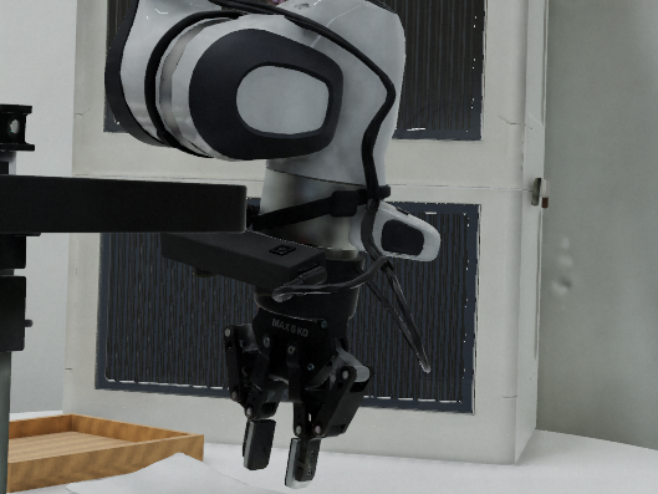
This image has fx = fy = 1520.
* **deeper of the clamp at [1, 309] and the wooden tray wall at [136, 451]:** wooden tray wall
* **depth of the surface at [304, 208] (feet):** 3.5
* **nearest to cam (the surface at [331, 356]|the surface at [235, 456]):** surface at [331, 356]
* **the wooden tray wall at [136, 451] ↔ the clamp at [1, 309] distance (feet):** 1.6
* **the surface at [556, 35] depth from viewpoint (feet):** 5.9
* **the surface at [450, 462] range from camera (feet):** 4.9
